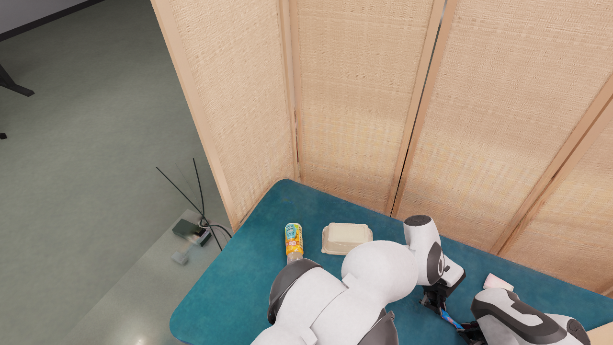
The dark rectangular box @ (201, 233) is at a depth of 6.6 feet.
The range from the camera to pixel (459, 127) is 3.8 feet.
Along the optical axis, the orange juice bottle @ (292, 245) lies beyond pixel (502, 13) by 0.7 feet.
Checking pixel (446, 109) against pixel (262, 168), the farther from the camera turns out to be pixel (262, 168).
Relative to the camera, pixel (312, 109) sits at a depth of 4.5 feet.
